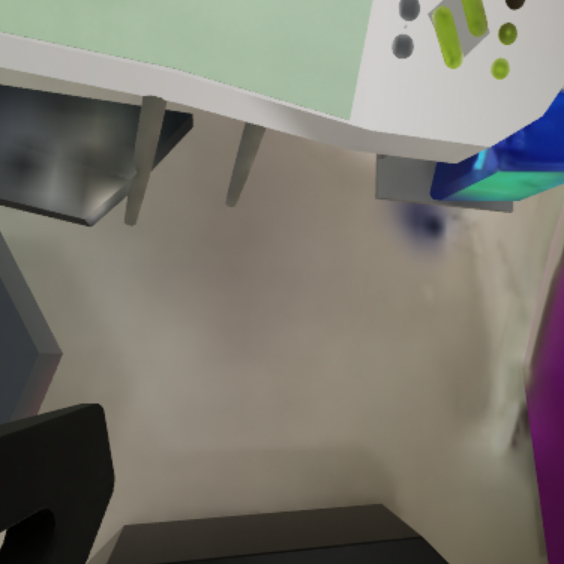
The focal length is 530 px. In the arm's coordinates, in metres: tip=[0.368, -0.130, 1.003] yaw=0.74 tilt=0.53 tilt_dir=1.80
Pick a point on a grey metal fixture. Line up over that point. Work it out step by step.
Grey metal fixture: pixel (87, 135)
Spot straight below the gripper: (212, 363)
Error right in the image ~ -0.091 m
Error up in the image ~ 0.142 m
Image right, in the arm's axes = (cos(yaw), sin(yaw)) = (cos(0.74), sin(0.74)) = (0.738, 0.674)
Image up, in the arm's axes = (-sin(yaw), cos(yaw)) = (-0.674, 0.738)
Move = error right * image right + error up * image up = -0.091 * (0.738, 0.674) + 0.142 * (-0.674, 0.738) = (-0.163, 0.043) m
New position = tip + move = (0.368, -0.130) + (-0.163, 0.043) = (0.205, -0.087) m
Distance to move = sqrt((-0.163)**2 + 0.043**2) = 0.169 m
Lined up before moving (within 0.02 m)? 0.169 >= 0.02, so no
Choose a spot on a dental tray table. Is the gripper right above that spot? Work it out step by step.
Dental tray table: pixel (480, 81)
Spot straight below the gripper: (212, 363)
Error right in the image ~ 0.125 m
Error up in the image ~ 0.168 m
Image right, in the arm's axes = (cos(yaw), sin(yaw)) = (cos(0.74), sin(0.74)) = (0.738, 0.674)
Image up, in the arm's axes = (-sin(yaw), cos(yaw)) = (-0.674, 0.738)
Move = error right * image right + error up * image up = 0.125 * (0.738, 0.674) + 0.168 * (-0.674, 0.738) = (-0.021, 0.208) m
New position = tip + move = (0.368, -0.130) + (-0.021, 0.208) = (0.347, 0.078) m
Distance to move = sqrt((-0.021)**2 + 0.208**2) = 0.209 m
Lined up (within 0.02 m)? 0.209 >= 0.02, so no
